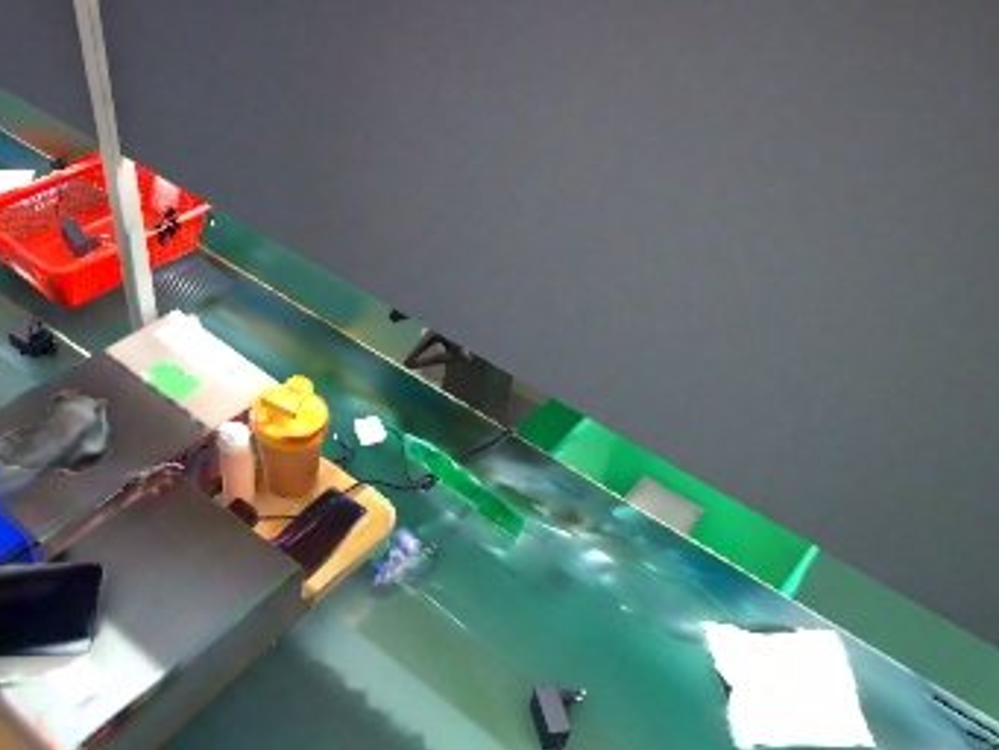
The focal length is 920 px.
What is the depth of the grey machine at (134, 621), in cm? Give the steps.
Actual size ≈ 34.4 cm
Edge pixels: (13, 729), (257, 513)
Size in the image = sqrt((257 - 13)^2 + (729 - 513)^2) = 326 px
Depth = focal length * actual size / size in the image = 920 * 34.4 / 326 = 97.1 cm
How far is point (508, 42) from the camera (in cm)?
69.6
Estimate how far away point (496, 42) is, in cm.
70.2
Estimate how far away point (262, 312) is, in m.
1.631
